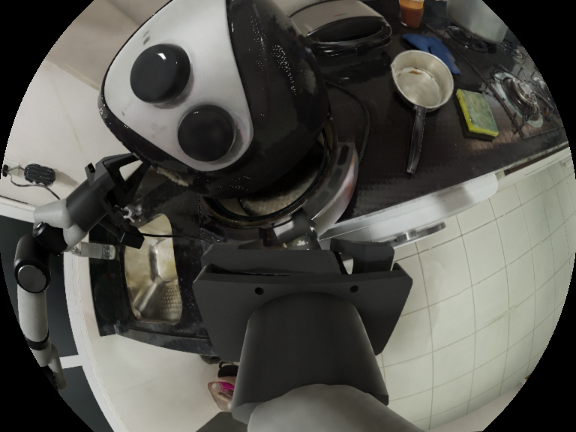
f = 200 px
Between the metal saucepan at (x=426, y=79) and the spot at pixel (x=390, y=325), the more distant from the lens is the metal saucepan at (x=426, y=79).
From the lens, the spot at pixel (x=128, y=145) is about one hundred thirty-three millimetres away.
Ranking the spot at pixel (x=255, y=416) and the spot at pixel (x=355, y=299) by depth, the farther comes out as the spot at pixel (x=355, y=299).
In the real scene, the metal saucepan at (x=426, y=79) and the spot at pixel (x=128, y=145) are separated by five hundred five millimetres, point to point.
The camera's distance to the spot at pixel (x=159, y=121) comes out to one hundred twenty-one millimetres.
